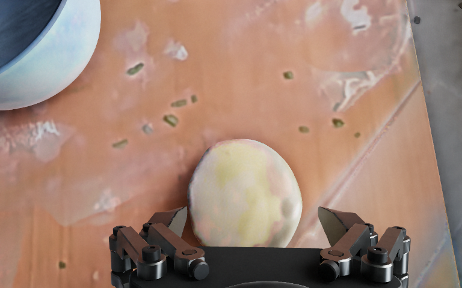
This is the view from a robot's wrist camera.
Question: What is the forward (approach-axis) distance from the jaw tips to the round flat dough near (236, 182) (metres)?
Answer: 0.005

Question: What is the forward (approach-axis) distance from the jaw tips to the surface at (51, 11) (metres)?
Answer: 0.070

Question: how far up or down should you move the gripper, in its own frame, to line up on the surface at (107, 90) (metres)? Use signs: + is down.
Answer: -0.082

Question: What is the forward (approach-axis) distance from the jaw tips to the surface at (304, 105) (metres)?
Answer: 0.050

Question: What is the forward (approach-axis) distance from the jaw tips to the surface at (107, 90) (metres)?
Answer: 0.053

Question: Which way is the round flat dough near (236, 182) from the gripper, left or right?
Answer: left

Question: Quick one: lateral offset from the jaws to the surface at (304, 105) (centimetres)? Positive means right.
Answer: +4.3

